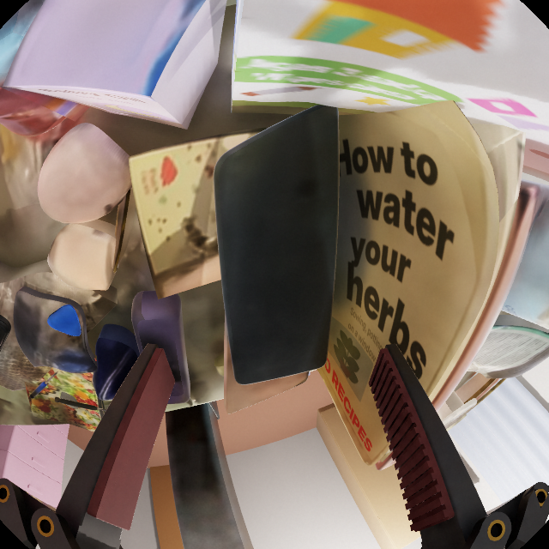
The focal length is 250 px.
shallower of the dark blue-grey slab at (300, 188) and the surface at (141, 80): surface at (141, 80)
the surface at (128, 341) vs the surface at (425, 263) nearer camera: surface at (425, 263)
measured distance the dark blue-grey slab at (300, 188) to the surface at (425, 263) (cm): 6.5
